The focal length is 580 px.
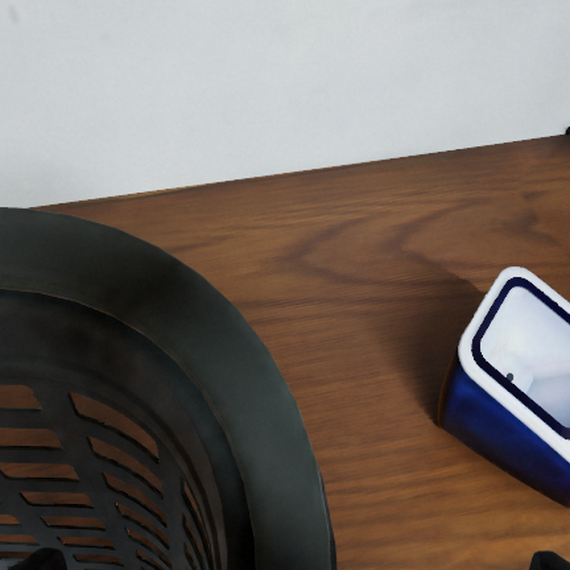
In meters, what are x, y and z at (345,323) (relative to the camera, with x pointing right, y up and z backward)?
(0.045, -0.030, -0.439)

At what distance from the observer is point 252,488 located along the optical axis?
0.089m

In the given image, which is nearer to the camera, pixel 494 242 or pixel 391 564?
pixel 391 564

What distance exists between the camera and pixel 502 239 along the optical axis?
492 mm

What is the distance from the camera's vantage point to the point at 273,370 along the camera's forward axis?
3.96 inches

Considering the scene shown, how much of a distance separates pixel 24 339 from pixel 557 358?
333mm

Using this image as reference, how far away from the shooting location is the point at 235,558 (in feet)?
0.293

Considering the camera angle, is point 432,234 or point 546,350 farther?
point 432,234

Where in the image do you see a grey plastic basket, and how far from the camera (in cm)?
(273, 564), 8.2 cm

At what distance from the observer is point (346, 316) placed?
0.444 metres

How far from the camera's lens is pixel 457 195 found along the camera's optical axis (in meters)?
0.521

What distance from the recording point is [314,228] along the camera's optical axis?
0.495m

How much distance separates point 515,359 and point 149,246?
31.9 centimetres

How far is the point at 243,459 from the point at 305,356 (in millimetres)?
332

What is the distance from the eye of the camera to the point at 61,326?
11.9cm

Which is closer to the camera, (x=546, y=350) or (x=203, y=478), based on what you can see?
(x=203, y=478)

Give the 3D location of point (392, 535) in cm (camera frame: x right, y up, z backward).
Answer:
(6.5, -15.2, -35.1)
